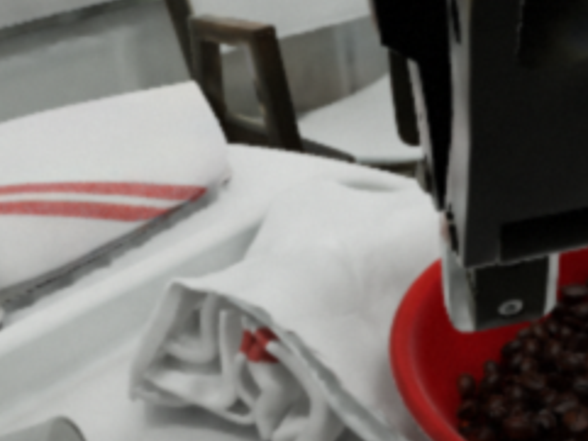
Tell me the distance between the towel at pixel (101, 166) and the spot at (364, 252).
[A] 35.4 cm
[B] 19.6 cm

B

From the camera's viewpoint, is the towel at pixel (101, 166) closer in than the spot at (364, 252)?
[A] No
[B] Yes

A

Depth to the spot at (364, 325), please.
[A] 18.4 cm
[B] 29.7 cm

B

Along the viewing direction, how far away is the spot at (411, 408)?
[A] 13.1 cm
[B] 23.3 cm

B

I need to know which is nearer the camera, the spot at (47, 339) or the spot at (391, 179).
[A] the spot at (47, 339)
[B] the spot at (391, 179)

A

which one closer to camera, the spot at (281, 274) or the spot at (184, 269)?
[A] the spot at (184, 269)
[B] the spot at (281, 274)

B

